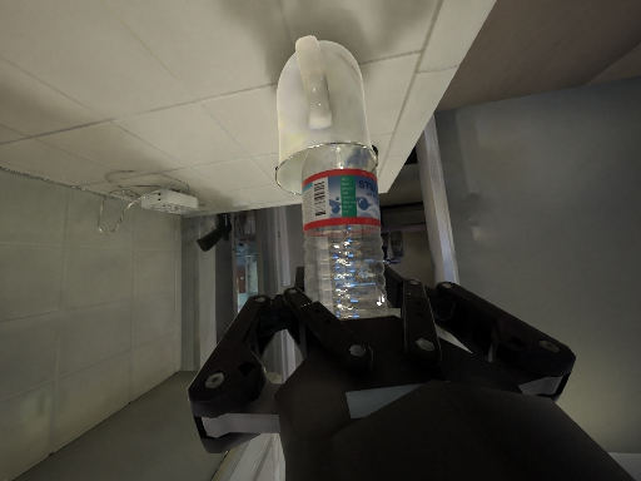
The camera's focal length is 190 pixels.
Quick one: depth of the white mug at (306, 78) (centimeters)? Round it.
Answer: 10 cm
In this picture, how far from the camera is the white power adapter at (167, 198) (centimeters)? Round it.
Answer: 37 cm
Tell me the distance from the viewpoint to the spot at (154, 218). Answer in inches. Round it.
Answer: 20 in
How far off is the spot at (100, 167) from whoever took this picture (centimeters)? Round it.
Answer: 30 cm
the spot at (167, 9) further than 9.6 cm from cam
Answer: yes
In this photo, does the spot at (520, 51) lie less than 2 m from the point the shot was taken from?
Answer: yes
